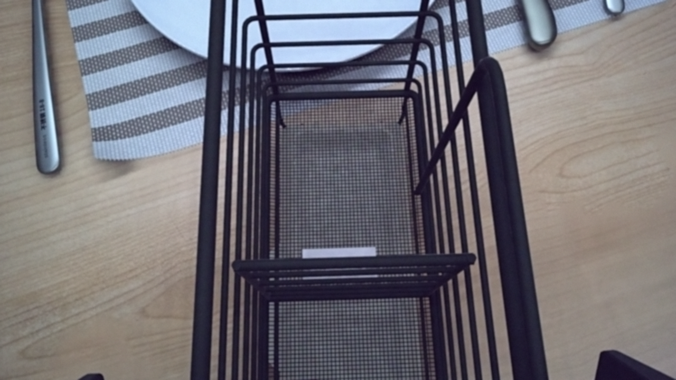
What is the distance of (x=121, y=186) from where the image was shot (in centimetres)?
27.7

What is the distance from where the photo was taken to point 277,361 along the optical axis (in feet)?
0.735

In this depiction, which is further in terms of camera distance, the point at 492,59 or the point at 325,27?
the point at 325,27

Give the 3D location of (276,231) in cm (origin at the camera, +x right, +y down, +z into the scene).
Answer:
(-2.8, 1.9, 24.2)

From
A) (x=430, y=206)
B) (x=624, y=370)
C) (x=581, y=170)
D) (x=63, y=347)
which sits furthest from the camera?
(x=581, y=170)

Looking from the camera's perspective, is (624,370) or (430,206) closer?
(624,370)

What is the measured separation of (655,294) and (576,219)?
0.051 metres

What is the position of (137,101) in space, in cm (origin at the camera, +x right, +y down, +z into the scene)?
(-11.1, -4.9, 29.0)

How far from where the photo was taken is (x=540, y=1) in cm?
30.0

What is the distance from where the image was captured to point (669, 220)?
0.271 m

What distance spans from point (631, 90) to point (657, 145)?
3.5 cm

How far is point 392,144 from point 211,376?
0.142m

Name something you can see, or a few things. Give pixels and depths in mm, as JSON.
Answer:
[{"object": "silver fork", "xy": [44, 94], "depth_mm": 286}, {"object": "table knife", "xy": [541, 29], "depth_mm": 294}, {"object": "black wire basket", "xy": [311, 281], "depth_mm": 187}]

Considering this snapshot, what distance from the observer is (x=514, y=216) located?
0.385 feet

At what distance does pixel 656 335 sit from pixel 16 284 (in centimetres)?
31.5

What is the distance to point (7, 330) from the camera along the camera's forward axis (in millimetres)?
254

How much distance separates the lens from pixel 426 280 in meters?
0.187

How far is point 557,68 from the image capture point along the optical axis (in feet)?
0.978
